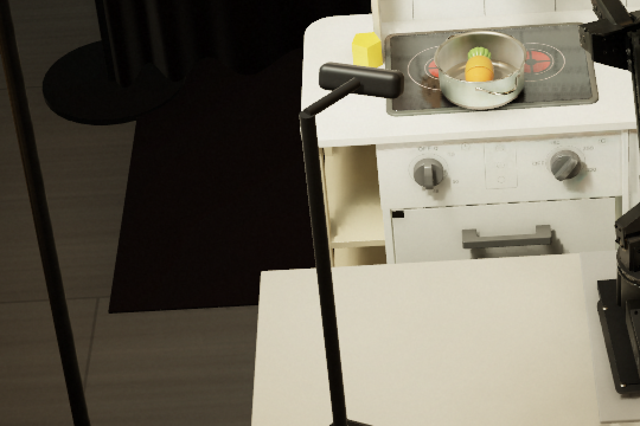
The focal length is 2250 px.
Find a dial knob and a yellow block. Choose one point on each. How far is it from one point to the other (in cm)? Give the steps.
Dial knob: at (560, 167), depth ≈ 293.7 cm
Yellow block: at (369, 50), depth ≈ 302.0 cm
Gap in the image plane ≈ 29.3 cm
Depth gap = 302.0 - 293.7 = 8.3 cm
Distance = sqrt(gap in the image plane^2 + depth gap^2) = sqrt(29.3^2 + 8.3^2) = 30.5 cm
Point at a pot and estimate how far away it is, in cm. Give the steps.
Location: (510, 62)
Opposite edges: (438, 70), (523, 70)
Apparent size = 523 - 438 = 85 px
Physical size ≈ 11.1 cm
Depth = focal length * physical size / apparent size = 2250 * 11.1 / 85 = 293.8 cm
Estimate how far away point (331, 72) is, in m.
2.306
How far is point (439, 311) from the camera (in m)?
2.805
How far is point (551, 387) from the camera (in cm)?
267.6
